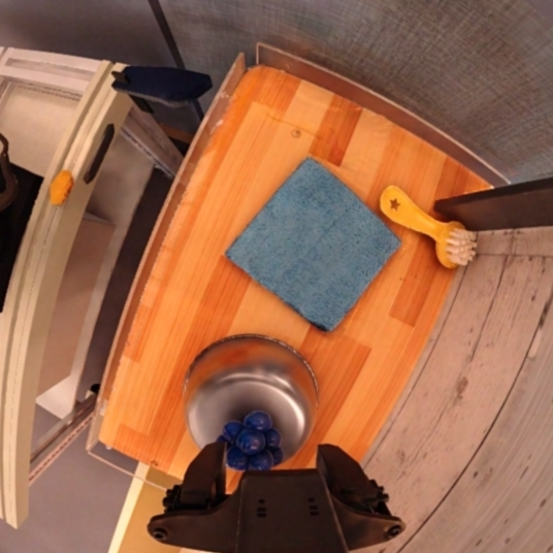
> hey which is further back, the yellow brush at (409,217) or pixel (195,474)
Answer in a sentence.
The yellow brush at (409,217) is farther.
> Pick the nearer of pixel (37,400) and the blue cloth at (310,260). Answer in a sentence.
It's the blue cloth at (310,260).
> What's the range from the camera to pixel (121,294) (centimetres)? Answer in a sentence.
It's roughly 76.9 centimetres from the lens.
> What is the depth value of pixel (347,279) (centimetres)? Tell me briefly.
Looks like 25.9 centimetres.
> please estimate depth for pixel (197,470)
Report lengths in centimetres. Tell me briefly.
Approximately 12.6 centimetres.
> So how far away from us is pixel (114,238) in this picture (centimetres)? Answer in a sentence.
It's roughly 57.6 centimetres from the lens.
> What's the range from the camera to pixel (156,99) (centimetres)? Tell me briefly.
24.9 centimetres, roughly.
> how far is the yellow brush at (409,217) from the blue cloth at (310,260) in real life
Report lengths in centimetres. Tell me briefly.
Roughly 9.7 centimetres.
